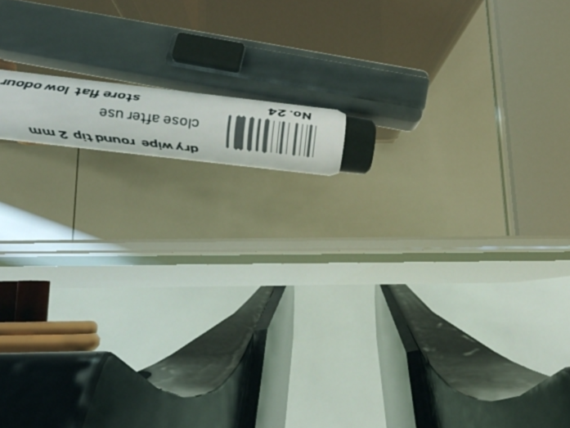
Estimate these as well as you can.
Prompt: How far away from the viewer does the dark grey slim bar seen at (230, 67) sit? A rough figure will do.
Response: 12 centimeters

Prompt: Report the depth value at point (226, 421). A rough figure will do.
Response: 7 centimeters

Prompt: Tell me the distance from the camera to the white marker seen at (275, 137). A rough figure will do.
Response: 11 centimeters

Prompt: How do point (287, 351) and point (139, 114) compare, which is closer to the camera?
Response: point (139, 114)

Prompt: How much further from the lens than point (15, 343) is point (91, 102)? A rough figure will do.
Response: 3 centimeters

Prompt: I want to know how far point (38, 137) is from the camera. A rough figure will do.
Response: 12 centimeters

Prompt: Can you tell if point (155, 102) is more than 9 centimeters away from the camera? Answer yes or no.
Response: yes

